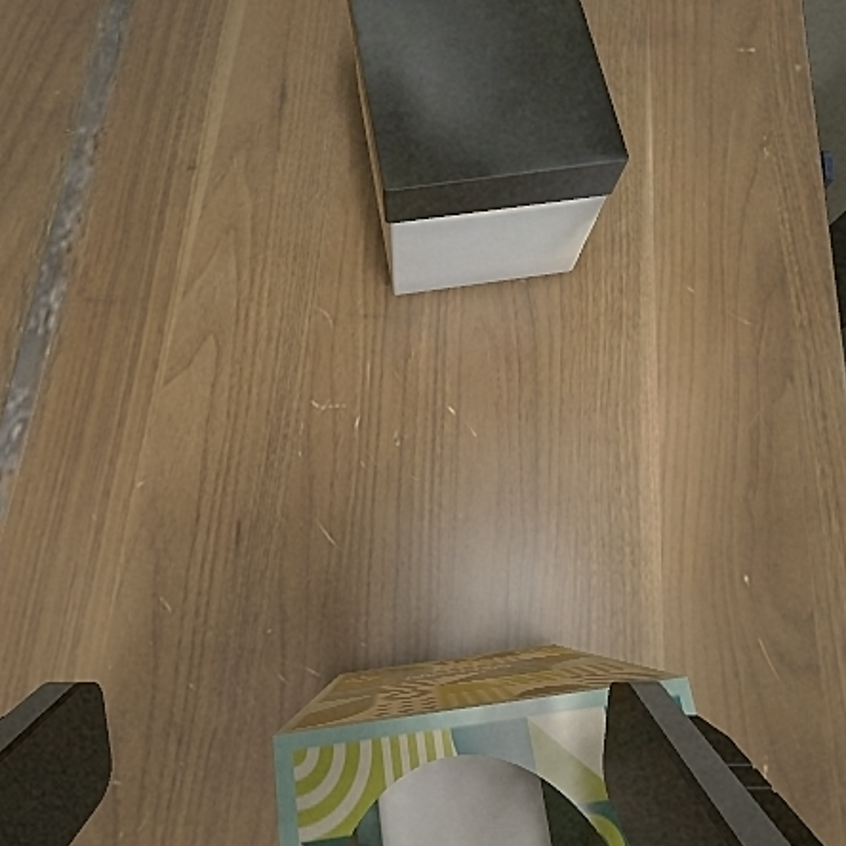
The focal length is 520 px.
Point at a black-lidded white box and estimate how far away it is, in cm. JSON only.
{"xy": [439, 35], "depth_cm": 25.2}
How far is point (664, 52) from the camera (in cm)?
35.6
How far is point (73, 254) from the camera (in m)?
0.316
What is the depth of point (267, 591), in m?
0.269
